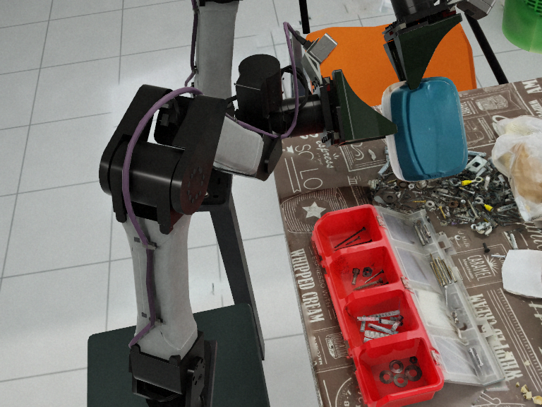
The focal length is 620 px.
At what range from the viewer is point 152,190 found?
59.0 cm

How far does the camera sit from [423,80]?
3.025 feet

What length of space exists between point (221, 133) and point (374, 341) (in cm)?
36.0

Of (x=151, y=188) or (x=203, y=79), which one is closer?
(x=151, y=188)

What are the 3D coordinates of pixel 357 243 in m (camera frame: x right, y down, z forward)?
(0.140, 0.065, 1.000)

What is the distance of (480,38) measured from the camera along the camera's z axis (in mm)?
1841

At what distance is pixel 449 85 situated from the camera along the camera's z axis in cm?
92.2

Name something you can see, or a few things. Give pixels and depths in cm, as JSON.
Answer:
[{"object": "red organizer box", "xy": [440, 331], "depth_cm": 86.1}]

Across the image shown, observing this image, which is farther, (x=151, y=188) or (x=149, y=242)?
(x=149, y=242)

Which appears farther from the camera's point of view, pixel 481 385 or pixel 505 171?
pixel 505 171

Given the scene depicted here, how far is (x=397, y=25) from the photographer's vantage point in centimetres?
88.1

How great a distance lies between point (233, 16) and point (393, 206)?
0.407 meters

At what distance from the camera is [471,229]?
99.7 cm

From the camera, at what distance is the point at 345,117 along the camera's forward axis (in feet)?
2.800

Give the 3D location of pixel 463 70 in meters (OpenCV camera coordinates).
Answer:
(0.536, -0.371, 1.720)

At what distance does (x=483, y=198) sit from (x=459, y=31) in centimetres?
97.7

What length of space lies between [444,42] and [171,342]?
141.5 cm

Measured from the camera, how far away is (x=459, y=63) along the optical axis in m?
1.740
